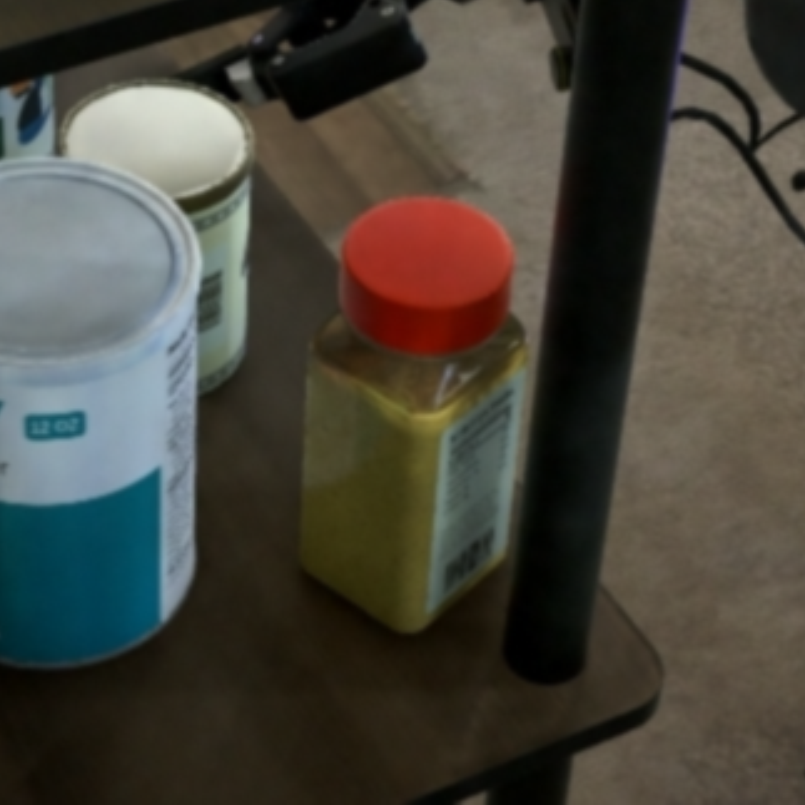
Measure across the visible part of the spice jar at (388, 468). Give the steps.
True size ≈ 7.3 cm
Edge pixels: (304, 465), (515, 474)
Size in the image = sqrt((515 - 304)^2 + (474 - 465)^2) = 211 px
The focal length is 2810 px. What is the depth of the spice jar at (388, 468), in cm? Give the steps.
Depth = focal length * true size / size in the image = 2810 * 7.3 / 211 = 97.2 cm
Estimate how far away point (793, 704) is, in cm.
228.7
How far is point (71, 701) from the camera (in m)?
0.94
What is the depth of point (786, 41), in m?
1.03
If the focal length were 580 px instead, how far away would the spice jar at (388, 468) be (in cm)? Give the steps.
Depth = focal length * true size / size in the image = 580 * 7.3 / 211 = 20.1 cm
